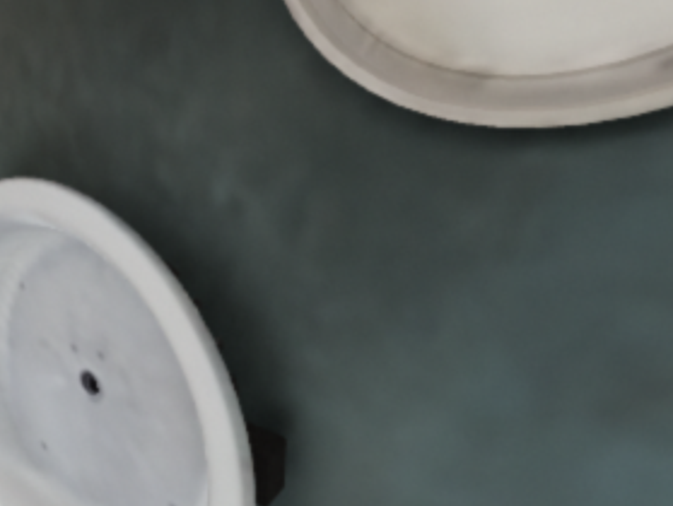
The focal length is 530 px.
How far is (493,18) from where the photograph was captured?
11.9 centimetres

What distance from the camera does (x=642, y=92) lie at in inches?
4.49

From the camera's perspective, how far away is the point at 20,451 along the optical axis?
20.6cm

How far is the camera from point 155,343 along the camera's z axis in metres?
0.168

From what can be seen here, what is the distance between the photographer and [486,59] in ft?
0.399

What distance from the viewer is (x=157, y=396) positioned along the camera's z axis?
0.173 metres

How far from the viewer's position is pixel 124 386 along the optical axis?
17.8 cm

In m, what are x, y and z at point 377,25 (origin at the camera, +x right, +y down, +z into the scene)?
(0.005, -0.052, 0.125)

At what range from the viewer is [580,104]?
0.386 feet

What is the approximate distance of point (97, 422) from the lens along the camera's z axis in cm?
18.8
